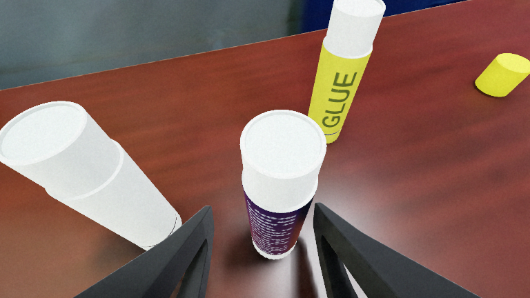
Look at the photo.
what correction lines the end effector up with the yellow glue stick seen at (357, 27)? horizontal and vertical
4.2 centimetres to the right and 7.9 centimetres up to line up with the yellow glue stick seen at (357, 27).
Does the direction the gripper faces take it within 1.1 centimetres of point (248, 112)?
no
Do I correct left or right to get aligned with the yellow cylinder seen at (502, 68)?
The yellow cylinder seen at (502, 68)? right.
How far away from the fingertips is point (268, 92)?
Roughly 12.0 centimetres.
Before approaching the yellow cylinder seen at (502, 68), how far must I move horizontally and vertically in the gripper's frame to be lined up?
In the tool frame, pointing the fingers straight at the yellow cylinder seen at (502, 68) calls for a shift of 18.7 centimetres to the right and 5.2 centimetres up.
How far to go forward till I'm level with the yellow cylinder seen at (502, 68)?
Estimated 10.0 centimetres.
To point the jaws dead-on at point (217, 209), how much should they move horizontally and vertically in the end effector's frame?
In the gripper's own frame, pointing the fingers straight at point (217, 209) calls for a shift of 2.7 centimetres to the left and 1.8 centimetres down.
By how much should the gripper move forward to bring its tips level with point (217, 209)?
Around 2.5 centimetres forward.
